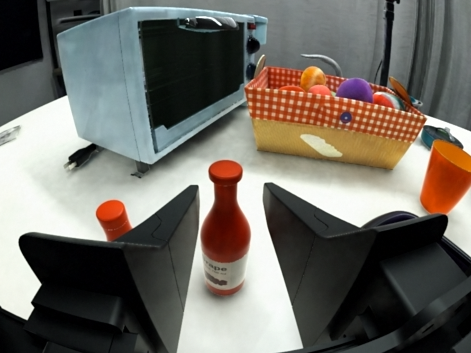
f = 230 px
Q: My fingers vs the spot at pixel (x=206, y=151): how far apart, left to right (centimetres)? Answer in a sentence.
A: With respect to the gripper tips, the lateral displacement of the spot at pixel (x=206, y=151) is 1.9 cm to the left.
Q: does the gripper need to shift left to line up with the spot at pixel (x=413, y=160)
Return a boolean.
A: False
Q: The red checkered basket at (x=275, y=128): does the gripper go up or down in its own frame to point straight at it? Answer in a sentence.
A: In the gripper's frame, the vertical direction toward the red checkered basket at (x=275, y=128) is down.
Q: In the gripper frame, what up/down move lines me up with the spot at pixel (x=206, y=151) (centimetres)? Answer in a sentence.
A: The up/down move of the end effector in its own frame that lines it up with the spot at pixel (x=206, y=151) is 6.1 cm down.
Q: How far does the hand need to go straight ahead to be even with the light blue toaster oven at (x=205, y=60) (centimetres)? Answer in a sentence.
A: Along the gripper's pointing direction, the light blue toaster oven at (x=205, y=60) lies ahead of the fingertips by 23.5 cm.
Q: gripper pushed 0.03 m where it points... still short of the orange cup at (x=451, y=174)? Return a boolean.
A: True
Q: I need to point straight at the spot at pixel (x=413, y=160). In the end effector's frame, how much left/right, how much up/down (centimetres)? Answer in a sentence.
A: In the tool frame, pointing the fingers straight at the spot at pixel (x=413, y=160) calls for a shift of 34.6 cm to the right and 5.8 cm down.
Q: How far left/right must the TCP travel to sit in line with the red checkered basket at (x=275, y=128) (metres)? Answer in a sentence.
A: The left-right offset of the red checkered basket at (x=275, y=128) with respect to the end effector is 0.076 m to the right.
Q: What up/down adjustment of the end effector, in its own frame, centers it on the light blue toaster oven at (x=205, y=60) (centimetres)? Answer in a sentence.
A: In the tool frame, the vertical correction needed to align with the light blue toaster oven at (x=205, y=60) is 7.1 cm up.
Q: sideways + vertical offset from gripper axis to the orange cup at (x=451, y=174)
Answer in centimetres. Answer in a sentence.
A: In the end effector's frame, pointing the fingers straight at the orange cup at (x=451, y=174) calls for a shift of 25.3 cm to the right and 1.8 cm down.
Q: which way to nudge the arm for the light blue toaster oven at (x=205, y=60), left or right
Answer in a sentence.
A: In the photo, the light blue toaster oven at (x=205, y=60) is found to the left of the gripper.
